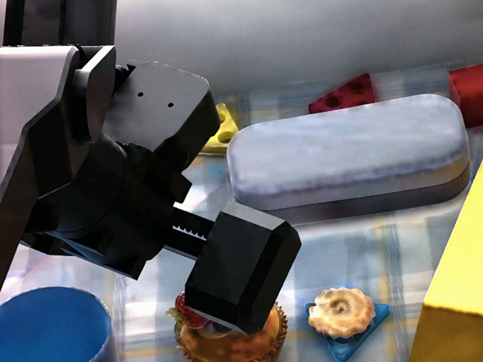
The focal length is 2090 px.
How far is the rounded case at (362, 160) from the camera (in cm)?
137.0
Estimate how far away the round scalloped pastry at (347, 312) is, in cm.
128.6
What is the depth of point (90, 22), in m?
1.058
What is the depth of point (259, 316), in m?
1.098
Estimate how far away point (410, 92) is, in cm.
147.2
